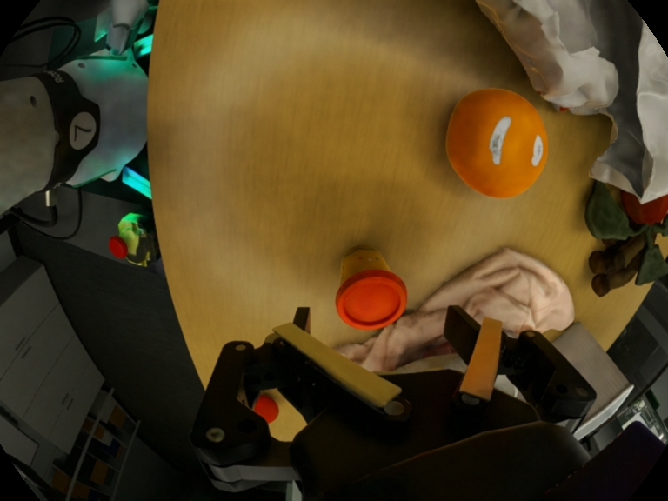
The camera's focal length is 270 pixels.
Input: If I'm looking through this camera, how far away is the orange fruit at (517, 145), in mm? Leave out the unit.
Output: 126
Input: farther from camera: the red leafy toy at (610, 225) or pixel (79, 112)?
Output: red leafy toy at (610, 225)
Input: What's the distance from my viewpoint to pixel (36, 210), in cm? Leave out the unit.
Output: 31.2
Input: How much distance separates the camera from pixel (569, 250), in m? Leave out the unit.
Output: 0.229
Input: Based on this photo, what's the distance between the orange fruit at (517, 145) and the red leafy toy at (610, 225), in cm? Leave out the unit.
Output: 19.6
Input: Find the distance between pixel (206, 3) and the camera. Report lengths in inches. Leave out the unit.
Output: 4.6
